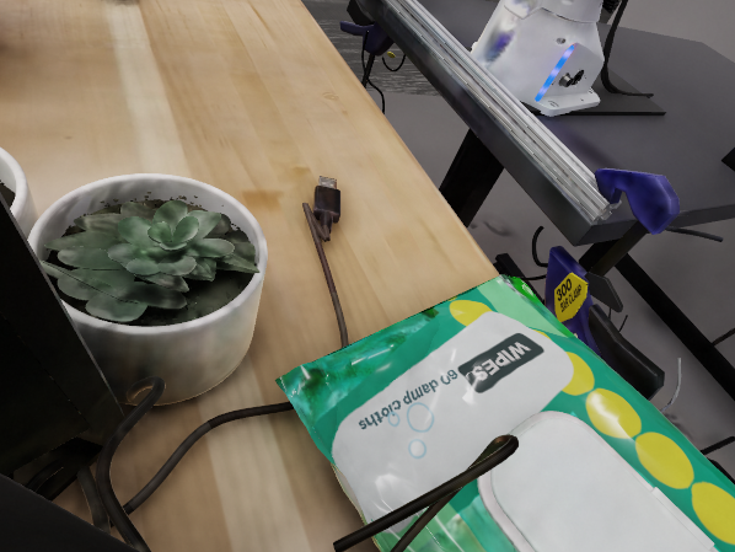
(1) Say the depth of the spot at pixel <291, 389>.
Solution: About 177 millimetres.
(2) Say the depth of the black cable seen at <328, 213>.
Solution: About 280 millimetres.
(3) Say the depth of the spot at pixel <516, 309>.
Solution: About 254 millimetres.
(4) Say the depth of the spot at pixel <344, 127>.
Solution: About 367 millimetres.
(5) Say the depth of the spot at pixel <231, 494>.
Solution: About 175 millimetres.
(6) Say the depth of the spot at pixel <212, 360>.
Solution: About 177 millimetres.
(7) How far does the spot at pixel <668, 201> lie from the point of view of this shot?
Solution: About 404 millimetres.
